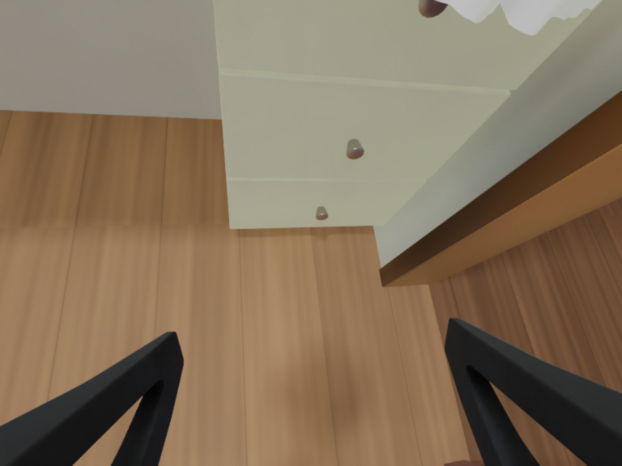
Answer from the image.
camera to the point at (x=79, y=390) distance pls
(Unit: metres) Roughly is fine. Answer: Around 0.07 metres.
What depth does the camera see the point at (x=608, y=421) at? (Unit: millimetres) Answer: The depth is 55 millimetres.
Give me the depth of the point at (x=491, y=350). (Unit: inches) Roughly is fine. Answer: About 3 inches.
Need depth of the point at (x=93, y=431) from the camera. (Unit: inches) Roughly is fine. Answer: I'd estimate 3 inches.
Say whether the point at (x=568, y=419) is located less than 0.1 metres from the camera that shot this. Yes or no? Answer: yes
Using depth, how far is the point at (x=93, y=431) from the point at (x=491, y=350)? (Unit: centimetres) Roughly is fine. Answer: Looks like 9 centimetres.
